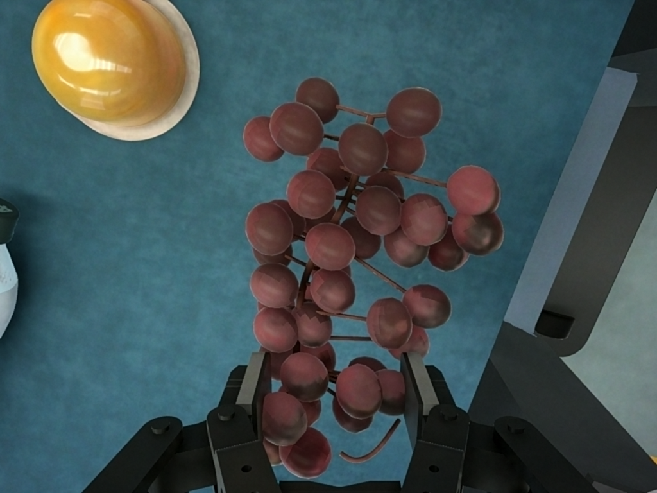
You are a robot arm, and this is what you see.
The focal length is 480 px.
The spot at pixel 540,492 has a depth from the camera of 12.1 cm.
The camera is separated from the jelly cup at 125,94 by 25.6 cm.
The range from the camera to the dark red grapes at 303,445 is 17.0 cm.
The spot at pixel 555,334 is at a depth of 103.0 cm.
